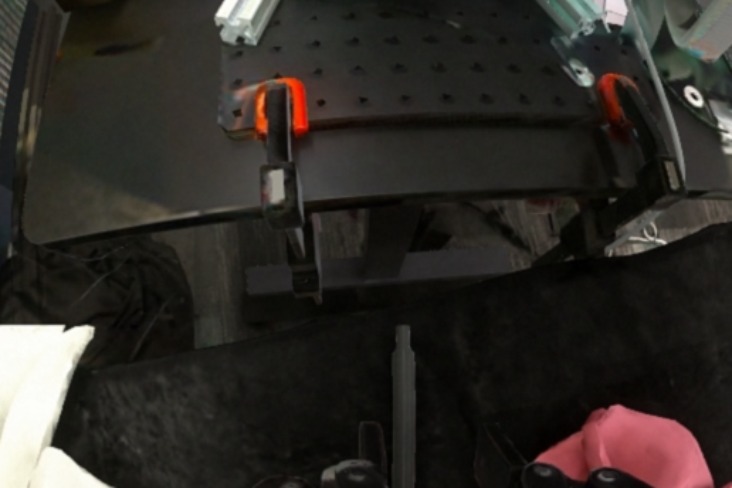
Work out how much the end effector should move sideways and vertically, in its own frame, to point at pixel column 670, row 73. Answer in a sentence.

The sideways and vertical offset from the gripper's axis to pixel column 670, row 73 is 232 mm to the right and 228 mm up.

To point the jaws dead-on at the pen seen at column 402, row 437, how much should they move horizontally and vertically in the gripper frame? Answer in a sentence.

To center the pen seen at column 402, row 437 on the tool axis, the gripper moves 6 mm to the left and 11 mm down.

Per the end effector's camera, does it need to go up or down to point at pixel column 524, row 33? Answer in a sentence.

Seen from the hand camera, aiming at pixel column 524, row 33 calls for a shift up.

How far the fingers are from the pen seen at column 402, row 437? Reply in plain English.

Distance from the fingertips to the pen seen at column 402, row 437: 37 mm.

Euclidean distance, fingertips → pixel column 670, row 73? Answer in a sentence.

Right now, pixel column 670, row 73 is 358 mm from the gripper tips.

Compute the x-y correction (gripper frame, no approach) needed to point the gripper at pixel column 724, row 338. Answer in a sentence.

Centering the claw on pixel column 724, row 338 means moving it 199 mm to the right and 28 mm up.

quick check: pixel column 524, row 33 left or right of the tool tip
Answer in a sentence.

Pixel column 524, row 33 is positioned to the gripper's right.

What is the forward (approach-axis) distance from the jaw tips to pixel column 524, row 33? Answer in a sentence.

The fingertips would draw even with pixel column 524, row 33 after a forward move of 134 mm.

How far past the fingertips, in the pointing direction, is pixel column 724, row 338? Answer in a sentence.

The along-axis distance from the fingertips to pixel column 724, row 338 works out to 59 mm.

